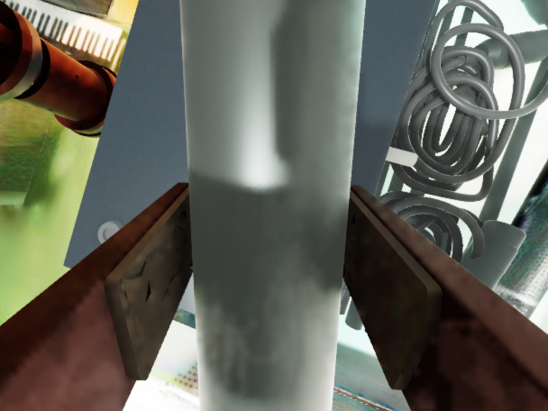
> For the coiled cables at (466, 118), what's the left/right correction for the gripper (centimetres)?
It comes to 16.0 cm to the right.
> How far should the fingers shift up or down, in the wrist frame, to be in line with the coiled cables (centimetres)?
I'd say 2.0 cm up.
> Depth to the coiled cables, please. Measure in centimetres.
18.8 cm, roughly.
